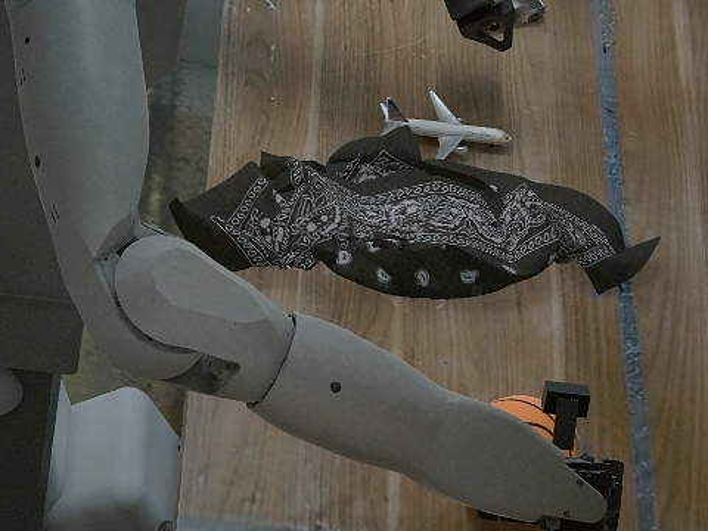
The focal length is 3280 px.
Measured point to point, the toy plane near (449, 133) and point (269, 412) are 0.9 metres apart.
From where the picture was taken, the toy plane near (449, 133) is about 3.7 metres away.
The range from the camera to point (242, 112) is 3.7 metres.
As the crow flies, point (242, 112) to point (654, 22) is 0.6 metres.
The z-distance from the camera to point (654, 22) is 4.0 metres.
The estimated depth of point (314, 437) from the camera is 2.9 metres.
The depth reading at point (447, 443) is 2.9 metres.
